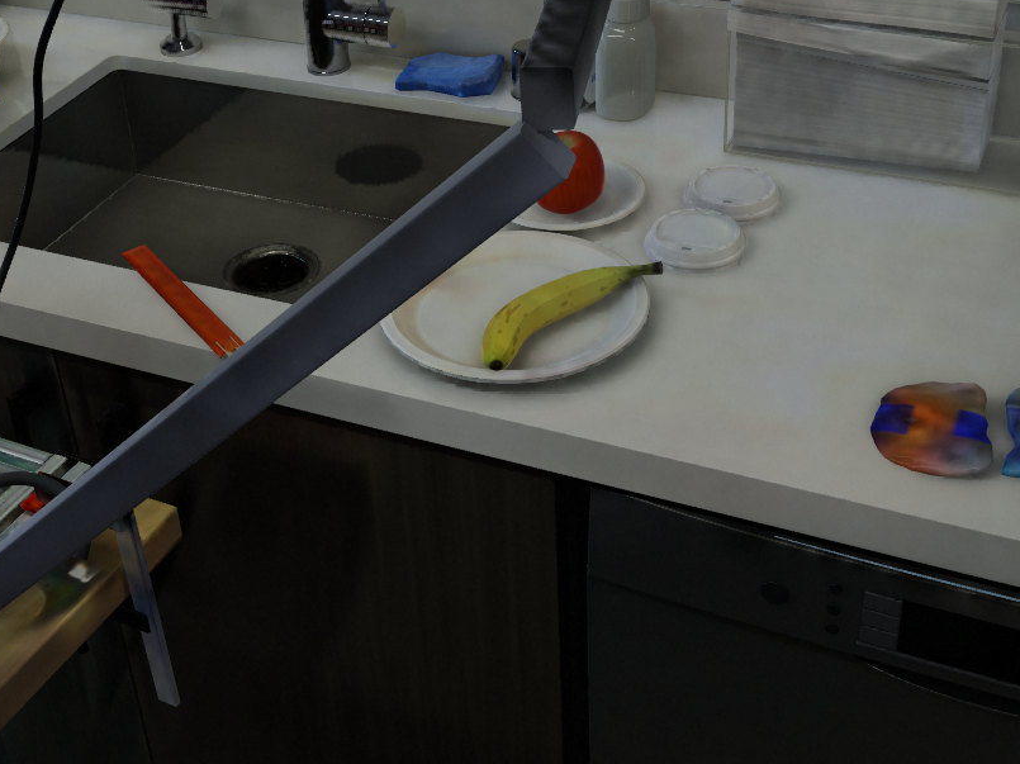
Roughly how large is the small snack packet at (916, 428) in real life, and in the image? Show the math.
True span ~ 8.1 cm
Endpoints: (870, 428), (986, 428)
Span in the image = 986 - 870 = 116 px
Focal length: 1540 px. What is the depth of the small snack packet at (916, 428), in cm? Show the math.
Distance from the camera = focal length * true span / span in the image = 1540 * 8.1 / 116 = 107.5 cm
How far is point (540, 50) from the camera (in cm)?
60.8
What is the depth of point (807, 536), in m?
1.124
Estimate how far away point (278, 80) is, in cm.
177.6
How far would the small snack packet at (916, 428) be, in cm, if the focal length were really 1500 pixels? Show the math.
Distance from the camera = focal length * true span / span in the image = 1500 * 8.1 / 116 = 104.7 cm
